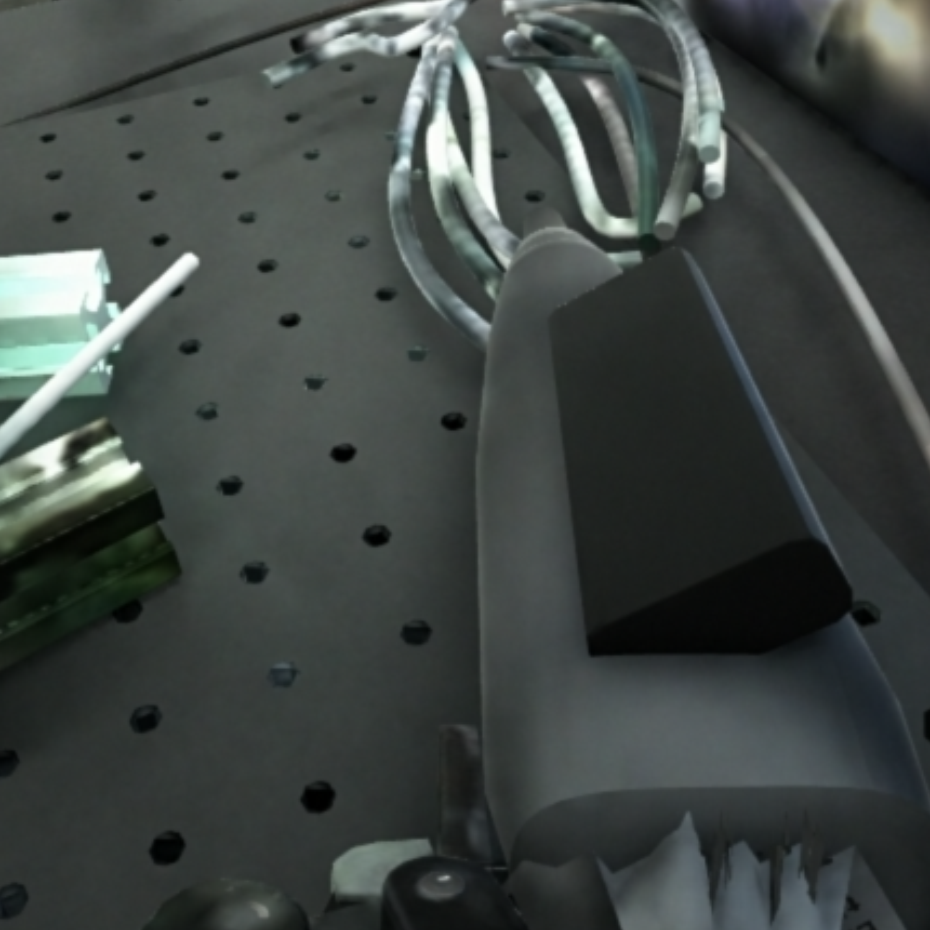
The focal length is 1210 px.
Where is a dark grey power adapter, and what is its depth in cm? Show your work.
Location: (617, 654)
Opposite edges: (480, 614), (854, 604)
Span in the image = sqrt((854 - 480)^2 + (614 - 604)^2) = 374 px
True span: about 4.4 cm
Distance = focal length * true span / span in the image = 1210 * 4.4 / 374 = 14.2 cm
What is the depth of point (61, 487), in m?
0.23
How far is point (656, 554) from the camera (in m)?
0.14
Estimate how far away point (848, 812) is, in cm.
11.5
